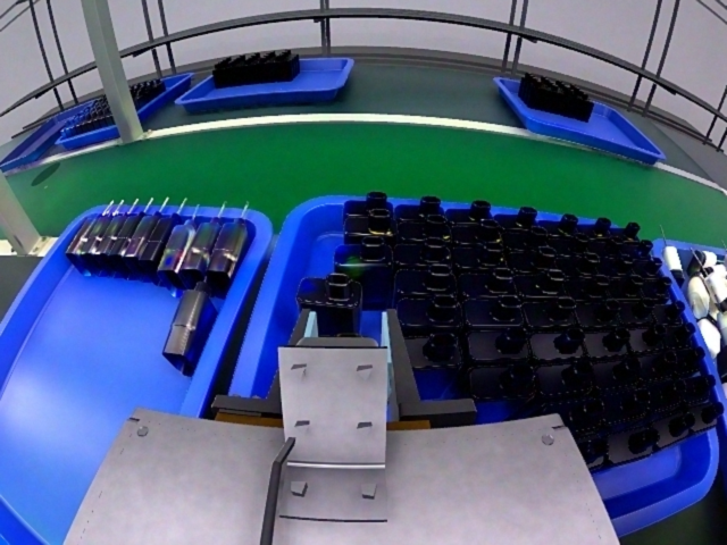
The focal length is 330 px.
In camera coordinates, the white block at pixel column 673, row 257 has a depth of 10.6 inches.
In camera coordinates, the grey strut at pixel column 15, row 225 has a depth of 11.7 inches.
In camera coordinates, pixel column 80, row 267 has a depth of 11.6 inches.
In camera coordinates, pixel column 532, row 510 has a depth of 2.5 inches.
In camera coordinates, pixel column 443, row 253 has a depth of 9.2 inches.
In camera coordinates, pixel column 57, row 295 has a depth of 11.0 inches.
